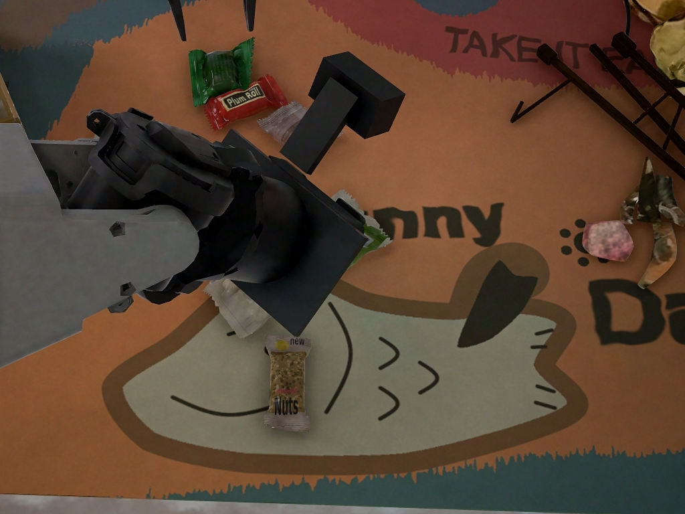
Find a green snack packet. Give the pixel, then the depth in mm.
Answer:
(233, 71), 1073 mm

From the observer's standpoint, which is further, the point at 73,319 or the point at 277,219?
the point at 277,219

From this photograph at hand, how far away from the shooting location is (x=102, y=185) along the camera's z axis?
2.001 feet

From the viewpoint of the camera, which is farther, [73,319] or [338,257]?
[338,257]

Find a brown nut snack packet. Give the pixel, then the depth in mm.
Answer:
(291,357), 935 mm

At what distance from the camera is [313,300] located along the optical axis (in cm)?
72.6

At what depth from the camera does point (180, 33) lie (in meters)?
1.05

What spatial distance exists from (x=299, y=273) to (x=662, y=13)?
531 millimetres

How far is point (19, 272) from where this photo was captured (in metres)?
0.57

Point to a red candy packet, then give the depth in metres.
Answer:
[255, 94], 1.064 metres

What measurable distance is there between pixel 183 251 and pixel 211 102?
48.3cm

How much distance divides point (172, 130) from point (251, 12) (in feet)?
1.49

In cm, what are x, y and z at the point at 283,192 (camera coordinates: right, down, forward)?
(-3.1, -3.4, 71.6)

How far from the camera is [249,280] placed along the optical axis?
2.359 feet

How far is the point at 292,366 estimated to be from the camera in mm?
931

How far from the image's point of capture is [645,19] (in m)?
1.14

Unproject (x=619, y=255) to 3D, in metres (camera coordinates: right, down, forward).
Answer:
(0.202, -0.001, 1.004)

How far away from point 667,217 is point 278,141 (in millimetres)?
297

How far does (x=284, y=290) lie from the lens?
733mm

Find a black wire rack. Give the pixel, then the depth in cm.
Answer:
[546,51], 109.8 cm

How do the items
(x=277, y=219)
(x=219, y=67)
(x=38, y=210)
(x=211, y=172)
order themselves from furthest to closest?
(x=219, y=67) → (x=277, y=219) → (x=211, y=172) → (x=38, y=210)
